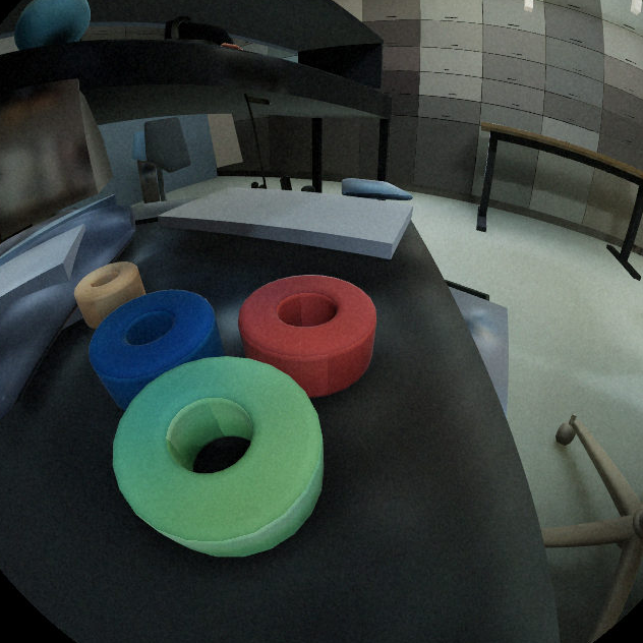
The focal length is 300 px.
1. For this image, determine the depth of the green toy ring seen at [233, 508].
3.4 cm
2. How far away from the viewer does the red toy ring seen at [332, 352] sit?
6.1 cm
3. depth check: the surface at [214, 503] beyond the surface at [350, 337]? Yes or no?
No
